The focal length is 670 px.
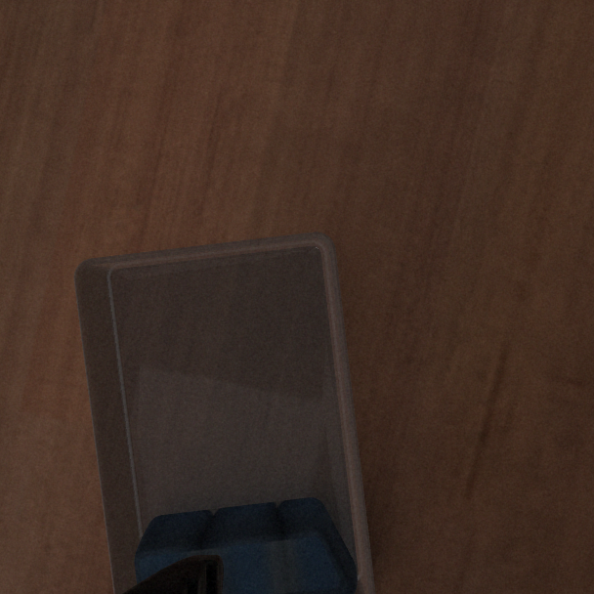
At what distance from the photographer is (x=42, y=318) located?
0.169 metres

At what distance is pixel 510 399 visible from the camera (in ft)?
0.560

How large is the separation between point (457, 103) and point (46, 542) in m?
0.152

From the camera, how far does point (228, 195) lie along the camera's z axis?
168mm

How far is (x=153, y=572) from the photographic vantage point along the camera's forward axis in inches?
5.79

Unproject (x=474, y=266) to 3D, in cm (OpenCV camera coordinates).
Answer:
(4.5, -0.8, 17.0)

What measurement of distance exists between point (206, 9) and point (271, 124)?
0.107ft

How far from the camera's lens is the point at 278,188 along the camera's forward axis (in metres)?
0.168

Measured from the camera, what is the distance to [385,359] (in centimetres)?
17.0

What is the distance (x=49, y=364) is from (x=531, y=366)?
122 millimetres

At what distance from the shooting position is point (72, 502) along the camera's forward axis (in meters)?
0.170

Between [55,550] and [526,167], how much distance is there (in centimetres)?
15.3

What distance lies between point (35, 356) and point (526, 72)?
0.142 meters

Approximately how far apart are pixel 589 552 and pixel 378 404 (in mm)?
66

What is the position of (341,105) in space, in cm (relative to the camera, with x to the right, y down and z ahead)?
(1.1, -4.8, 16.8)

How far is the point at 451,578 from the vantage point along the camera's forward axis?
0.565 feet

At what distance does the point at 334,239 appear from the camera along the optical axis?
0.169m

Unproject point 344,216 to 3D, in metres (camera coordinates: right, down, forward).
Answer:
(0.012, -0.020, 0.169)
